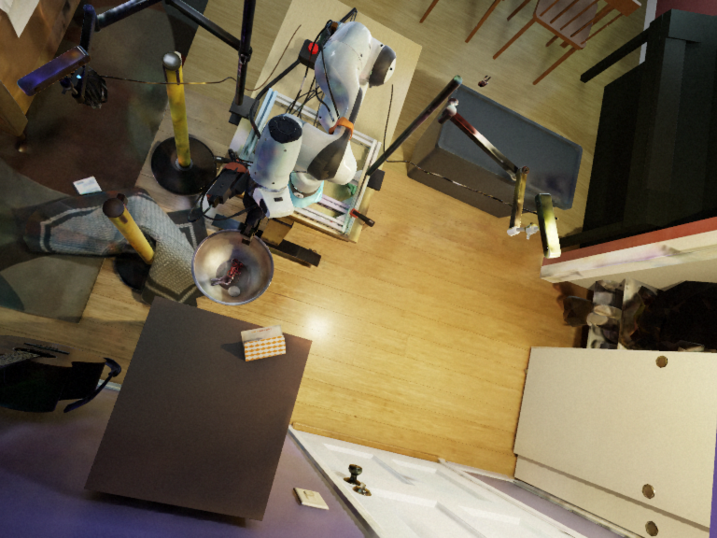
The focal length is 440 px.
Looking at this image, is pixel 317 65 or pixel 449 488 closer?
pixel 317 65

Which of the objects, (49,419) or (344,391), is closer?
(49,419)

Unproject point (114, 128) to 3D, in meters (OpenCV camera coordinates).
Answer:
(-1.330, -0.766, 2.339)

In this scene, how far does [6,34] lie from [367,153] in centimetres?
151.2

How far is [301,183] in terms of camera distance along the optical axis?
1488 millimetres

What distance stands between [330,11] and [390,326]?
1.709 metres

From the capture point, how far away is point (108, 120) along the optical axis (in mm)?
2336

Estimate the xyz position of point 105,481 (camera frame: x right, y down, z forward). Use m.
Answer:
(-0.508, 0.427, 0.864)

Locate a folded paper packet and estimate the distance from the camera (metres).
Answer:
[268, 343], 0.980 metres

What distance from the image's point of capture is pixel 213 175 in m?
2.459

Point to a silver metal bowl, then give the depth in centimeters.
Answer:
(251,287), 112.4 centimeters

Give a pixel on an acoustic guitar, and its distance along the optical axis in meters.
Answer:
(38, 389), 1.247 meters

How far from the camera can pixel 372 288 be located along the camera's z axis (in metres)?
2.701

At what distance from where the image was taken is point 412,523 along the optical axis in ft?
4.489

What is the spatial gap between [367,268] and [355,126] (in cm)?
103.9

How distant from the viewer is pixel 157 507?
3.022 feet

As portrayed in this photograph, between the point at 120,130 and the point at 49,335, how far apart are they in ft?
3.728

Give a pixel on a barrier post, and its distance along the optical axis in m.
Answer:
[170, 161], 2.365 m

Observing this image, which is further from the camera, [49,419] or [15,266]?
[15,266]

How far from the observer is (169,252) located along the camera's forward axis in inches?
83.52

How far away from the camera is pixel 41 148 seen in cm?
220.9

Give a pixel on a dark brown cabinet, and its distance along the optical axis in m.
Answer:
(219, 449), 0.939 m
